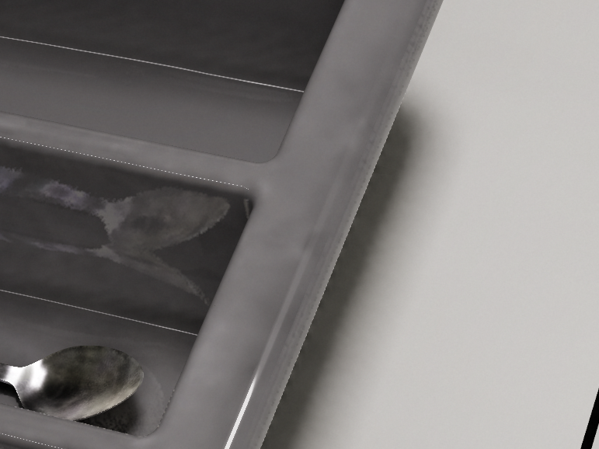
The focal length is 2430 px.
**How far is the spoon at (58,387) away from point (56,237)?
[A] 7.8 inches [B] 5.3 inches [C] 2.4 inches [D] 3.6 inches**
[C]

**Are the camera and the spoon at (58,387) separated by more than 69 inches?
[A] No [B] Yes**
[A]

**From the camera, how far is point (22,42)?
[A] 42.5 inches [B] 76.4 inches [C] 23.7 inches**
[A]

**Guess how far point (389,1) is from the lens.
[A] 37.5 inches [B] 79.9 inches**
[A]

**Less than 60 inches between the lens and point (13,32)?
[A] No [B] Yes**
[B]

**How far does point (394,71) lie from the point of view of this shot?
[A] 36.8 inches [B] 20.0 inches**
[A]

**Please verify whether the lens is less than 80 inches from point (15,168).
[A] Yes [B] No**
[A]

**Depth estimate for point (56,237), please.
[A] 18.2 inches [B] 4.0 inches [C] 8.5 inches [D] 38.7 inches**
[D]

